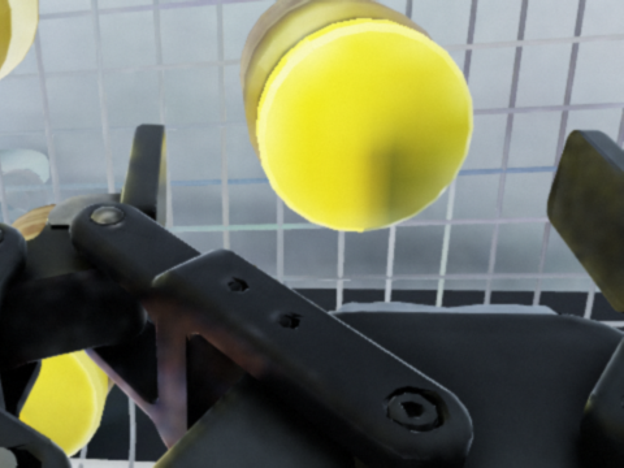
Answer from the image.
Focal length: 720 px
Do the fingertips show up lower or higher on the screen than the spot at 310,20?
lower
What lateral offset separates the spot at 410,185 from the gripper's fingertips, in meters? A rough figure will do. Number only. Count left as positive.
-0.03
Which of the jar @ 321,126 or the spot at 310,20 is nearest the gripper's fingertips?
jar @ 321,126
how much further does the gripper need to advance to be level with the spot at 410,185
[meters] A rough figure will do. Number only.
0.04
